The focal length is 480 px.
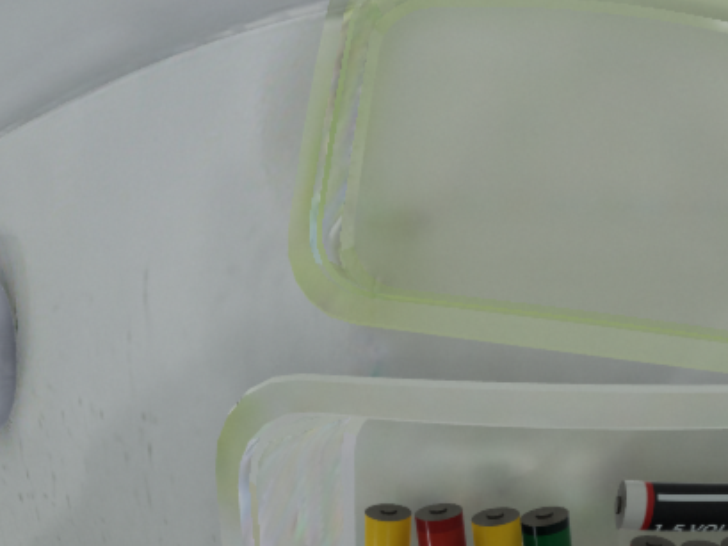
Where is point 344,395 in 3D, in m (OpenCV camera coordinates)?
(-0.004, 0.023, 0.086)

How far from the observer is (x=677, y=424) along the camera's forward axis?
0.214ft

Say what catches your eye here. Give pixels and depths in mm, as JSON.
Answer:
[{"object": "red battery", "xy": [442, 523], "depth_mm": 112}]

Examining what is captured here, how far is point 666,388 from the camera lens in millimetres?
68

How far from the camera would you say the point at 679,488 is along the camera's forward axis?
95mm

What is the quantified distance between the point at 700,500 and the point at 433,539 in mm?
73

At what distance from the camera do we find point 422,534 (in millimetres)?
115

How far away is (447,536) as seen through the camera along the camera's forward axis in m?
0.112

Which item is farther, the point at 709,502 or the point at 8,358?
the point at 8,358

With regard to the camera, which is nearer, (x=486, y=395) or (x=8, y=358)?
(x=486, y=395)

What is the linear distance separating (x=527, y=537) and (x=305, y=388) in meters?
0.073

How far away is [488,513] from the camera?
0.115 m

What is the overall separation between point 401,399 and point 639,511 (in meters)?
0.073

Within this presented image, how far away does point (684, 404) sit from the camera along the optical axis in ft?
0.214

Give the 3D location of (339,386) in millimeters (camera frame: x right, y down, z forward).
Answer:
(-5, 21, 87)

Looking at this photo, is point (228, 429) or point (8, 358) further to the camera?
point (8, 358)

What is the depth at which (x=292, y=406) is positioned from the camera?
0.090 m

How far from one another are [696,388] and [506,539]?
68 millimetres
